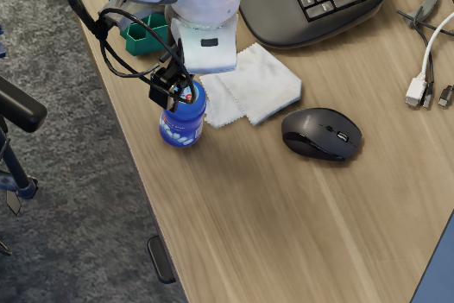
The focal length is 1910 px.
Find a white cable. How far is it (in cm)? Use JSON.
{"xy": [415, 95], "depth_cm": 260.8}
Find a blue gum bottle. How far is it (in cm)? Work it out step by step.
Location: (192, 127)
Opposite edges: (158, 130), (202, 123)
Size in the image = sqrt((202 - 158)**2 + (130 - 123)**2) = 45 px
True size ~ 6.1 cm
Depth = focal length * true size / size in the image = 1910 * 6.1 / 45 = 258.9 cm
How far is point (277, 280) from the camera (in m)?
2.48
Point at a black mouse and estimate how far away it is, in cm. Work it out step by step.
Location: (334, 141)
Opposite edges: (280, 126), (360, 139)
Size in the image = sqrt((360 - 280)**2 + (139 - 126)**2) = 81 px
True size ~ 11.0 cm
Depth = focal length * true size / size in the image = 1910 * 11.0 / 81 = 259.4 cm
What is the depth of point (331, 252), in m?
2.50
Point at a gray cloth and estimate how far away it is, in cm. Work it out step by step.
Location: (261, 78)
Opposite edges: (207, 114), (284, 66)
Size in the image = sqrt((284 - 207)**2 + (114 - 66)**2) = 91 px
True size ~ 12.9 cm
Depth = focal length * true size / size in the image = 1910 * 12.9 / 91 = 270.8 cm
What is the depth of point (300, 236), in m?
2.51
